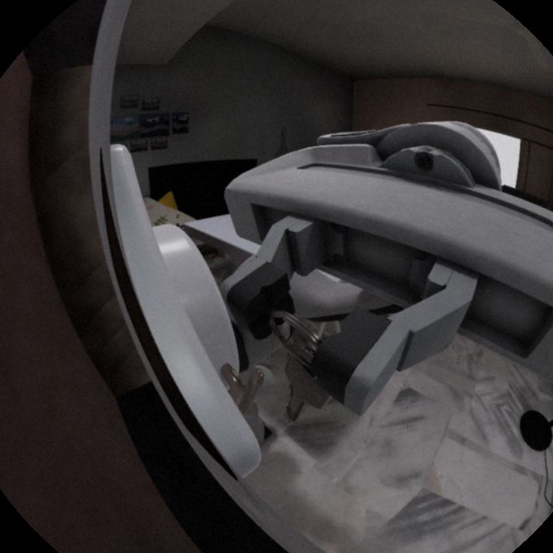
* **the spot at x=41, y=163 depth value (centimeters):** 24.7
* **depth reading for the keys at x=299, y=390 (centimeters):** 8.0
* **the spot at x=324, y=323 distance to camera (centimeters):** 111.4
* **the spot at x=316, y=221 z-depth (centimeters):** 9.1
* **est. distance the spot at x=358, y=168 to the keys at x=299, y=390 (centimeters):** 11.5
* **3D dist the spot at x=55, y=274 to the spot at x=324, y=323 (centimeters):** 104.5
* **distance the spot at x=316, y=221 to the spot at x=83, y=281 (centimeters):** 49.5
